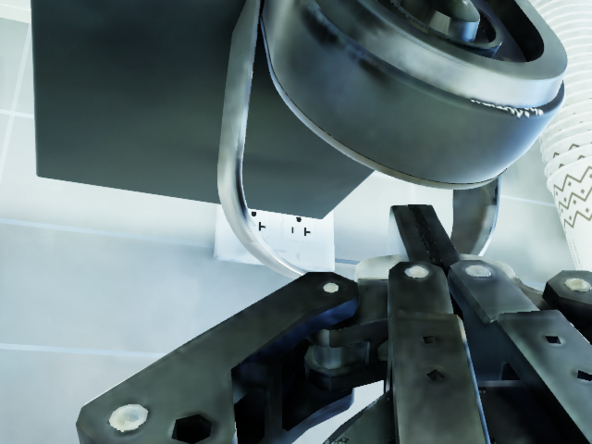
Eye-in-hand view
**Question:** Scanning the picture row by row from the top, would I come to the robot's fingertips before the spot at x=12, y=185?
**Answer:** No.

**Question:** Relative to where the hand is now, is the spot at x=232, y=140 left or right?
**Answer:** Confirmed: left.

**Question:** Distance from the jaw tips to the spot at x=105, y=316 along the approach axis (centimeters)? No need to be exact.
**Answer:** About 28 cm.

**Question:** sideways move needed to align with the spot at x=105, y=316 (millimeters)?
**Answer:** My estimate is 191 mm to the left.

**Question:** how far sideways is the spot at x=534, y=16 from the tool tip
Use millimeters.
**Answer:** About 62 mm to the right.

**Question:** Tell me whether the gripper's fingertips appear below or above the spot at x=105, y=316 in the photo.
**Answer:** In the photo, the gripper's fingertips are above the spot at x=105, y=316.

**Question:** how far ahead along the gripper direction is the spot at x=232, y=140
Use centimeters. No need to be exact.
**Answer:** 7 cm in the pointing direction.

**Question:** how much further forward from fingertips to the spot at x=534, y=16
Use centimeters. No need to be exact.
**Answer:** Approx. 10 cm.

